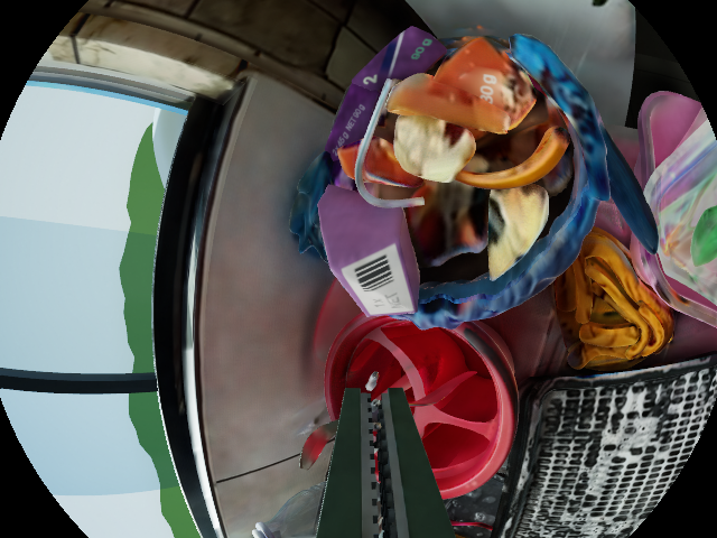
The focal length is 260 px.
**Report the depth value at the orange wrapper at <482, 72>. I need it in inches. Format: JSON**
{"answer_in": 4.2}

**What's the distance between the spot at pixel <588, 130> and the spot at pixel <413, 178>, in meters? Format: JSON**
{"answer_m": 0.092}

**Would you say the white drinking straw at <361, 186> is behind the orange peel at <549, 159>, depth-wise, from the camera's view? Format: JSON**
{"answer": true}

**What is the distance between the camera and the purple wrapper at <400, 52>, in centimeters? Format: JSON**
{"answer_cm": 12.7}

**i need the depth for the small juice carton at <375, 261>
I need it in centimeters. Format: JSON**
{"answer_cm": 11.4}

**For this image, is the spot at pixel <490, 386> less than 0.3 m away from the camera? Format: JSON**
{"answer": true}

